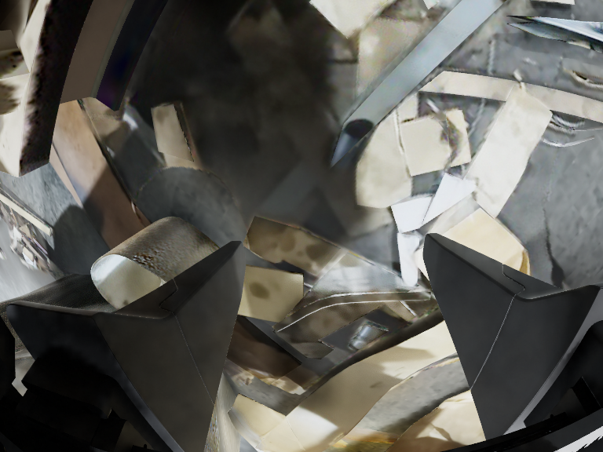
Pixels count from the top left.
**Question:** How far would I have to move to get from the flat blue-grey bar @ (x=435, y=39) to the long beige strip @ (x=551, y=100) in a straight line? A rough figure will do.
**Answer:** The real-world distance between the flat blue-grey bar @ (x=435, y=39) and the long beige strip @ (x=551, y=100) is approximately 9 centimeters.

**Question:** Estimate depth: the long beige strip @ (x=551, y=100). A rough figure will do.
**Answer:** The depth at the long beige strip @ (x=551, y=100) is 16 centimeters.

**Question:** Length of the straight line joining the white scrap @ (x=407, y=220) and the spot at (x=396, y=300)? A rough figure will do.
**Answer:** Between the white scrap @ (x=407, y=220) and the spot at (x=396, y=300), the distance is 8 centimeters.

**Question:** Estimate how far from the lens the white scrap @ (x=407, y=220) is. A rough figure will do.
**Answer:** From where the picture was taken, the white scrap @ (x=407, y=220) is about 22 centimeters away.

